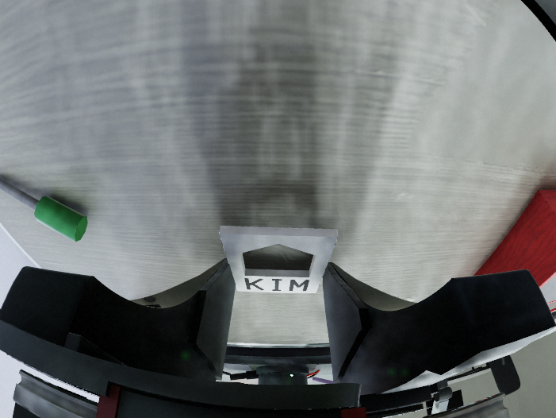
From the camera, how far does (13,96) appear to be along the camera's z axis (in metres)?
0.07

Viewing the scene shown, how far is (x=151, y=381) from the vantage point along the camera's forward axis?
0.02 meters

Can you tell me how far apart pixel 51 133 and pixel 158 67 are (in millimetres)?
64

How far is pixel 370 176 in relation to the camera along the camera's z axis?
0.10 meters

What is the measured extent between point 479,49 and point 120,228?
0.18 m

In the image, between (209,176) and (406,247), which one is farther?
(406,247)

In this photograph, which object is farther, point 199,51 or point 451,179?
point 451,179

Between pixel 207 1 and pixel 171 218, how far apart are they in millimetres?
97

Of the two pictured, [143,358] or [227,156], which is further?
[227,156]

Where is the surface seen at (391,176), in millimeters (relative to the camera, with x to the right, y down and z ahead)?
(47, -14, 105)

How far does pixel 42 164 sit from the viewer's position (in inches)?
3.88

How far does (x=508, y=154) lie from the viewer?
91 mm

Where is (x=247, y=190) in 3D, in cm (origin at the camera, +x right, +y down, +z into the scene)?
(-1.3, -0.8, 11.2)

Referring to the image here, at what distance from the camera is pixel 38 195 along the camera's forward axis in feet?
0.38

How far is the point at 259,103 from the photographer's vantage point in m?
0.08

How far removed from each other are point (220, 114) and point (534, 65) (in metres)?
0.12

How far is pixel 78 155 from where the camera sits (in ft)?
0.32

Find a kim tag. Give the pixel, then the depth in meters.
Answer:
(320, 245), 0.112 meters
